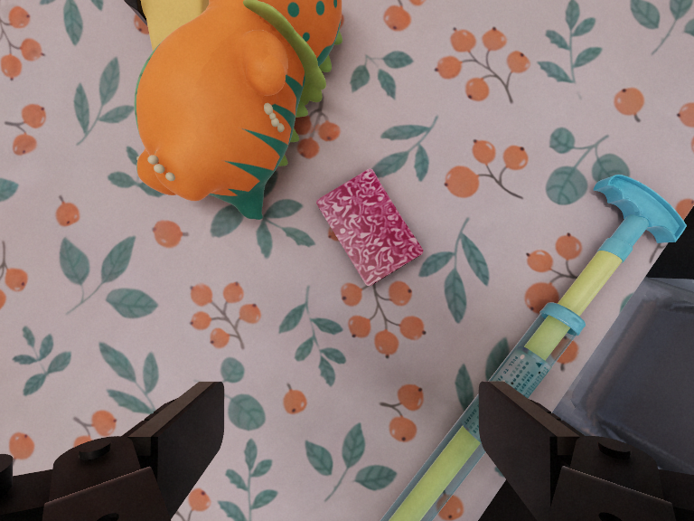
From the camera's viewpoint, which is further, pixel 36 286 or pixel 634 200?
pixel 36 286

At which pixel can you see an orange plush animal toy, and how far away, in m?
(193, 83), 0.185 m

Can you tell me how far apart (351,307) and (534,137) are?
8.65 inches

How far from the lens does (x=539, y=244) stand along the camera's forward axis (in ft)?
0.907

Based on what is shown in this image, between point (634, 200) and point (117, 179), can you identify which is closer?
point (634, 200)

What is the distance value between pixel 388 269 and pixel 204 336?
0.177 m

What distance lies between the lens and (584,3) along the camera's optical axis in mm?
279

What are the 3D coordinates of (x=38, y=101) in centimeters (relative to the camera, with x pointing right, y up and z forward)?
(-29.2, 15.0, 29.9)

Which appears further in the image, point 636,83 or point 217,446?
point 636,83

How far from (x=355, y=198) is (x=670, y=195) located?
0.888ft

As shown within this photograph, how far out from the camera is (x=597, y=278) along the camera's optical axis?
9.81 inches

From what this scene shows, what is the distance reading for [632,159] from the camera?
0.900 ft

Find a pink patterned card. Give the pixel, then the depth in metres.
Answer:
(362,225), 0.276 metres

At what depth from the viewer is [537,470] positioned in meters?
0.074

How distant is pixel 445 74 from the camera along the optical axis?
0.283 meters

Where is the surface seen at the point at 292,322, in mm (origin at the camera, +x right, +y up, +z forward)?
(-49, -56, 285)

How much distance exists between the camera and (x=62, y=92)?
29.8cm

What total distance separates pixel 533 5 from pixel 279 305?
34.9 centimetres

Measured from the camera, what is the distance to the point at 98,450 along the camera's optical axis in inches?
2.35
